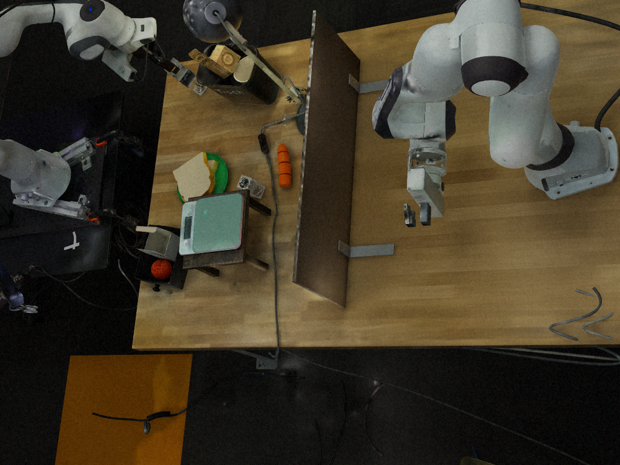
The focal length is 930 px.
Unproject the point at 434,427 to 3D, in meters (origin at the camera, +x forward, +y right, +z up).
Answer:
(2.959, 0.398, -0.622)

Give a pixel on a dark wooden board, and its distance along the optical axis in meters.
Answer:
[319, 274], 2.283 meters

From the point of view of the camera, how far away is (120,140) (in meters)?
2.96

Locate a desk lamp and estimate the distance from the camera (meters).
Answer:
(207,14), 2.247 meters

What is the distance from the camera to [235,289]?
8.493ft

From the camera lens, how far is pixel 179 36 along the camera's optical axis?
3967 mm

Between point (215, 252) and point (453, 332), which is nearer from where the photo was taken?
point (453, 332)

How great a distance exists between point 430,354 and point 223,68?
1.15 metres

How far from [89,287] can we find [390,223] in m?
1.80

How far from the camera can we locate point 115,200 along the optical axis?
9.846ft

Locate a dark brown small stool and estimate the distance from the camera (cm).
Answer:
[234, 258], 244.2 cm

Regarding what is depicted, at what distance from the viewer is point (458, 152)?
2.38 m

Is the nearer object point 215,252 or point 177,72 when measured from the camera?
point 215,252

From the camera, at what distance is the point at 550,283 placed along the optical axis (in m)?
2.18

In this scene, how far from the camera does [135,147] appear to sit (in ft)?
9.88

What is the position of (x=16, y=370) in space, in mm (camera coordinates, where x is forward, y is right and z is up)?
(3866, -1225, -578)

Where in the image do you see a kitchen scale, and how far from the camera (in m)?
(197, 230), 2.492 m

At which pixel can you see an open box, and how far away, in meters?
[169,246], 2.651 meters

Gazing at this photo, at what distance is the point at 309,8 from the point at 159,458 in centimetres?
183.1

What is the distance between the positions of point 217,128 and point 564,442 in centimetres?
140.1

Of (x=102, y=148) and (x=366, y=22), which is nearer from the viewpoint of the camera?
(x=102, y=148)

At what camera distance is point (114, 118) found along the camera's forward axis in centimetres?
299.4
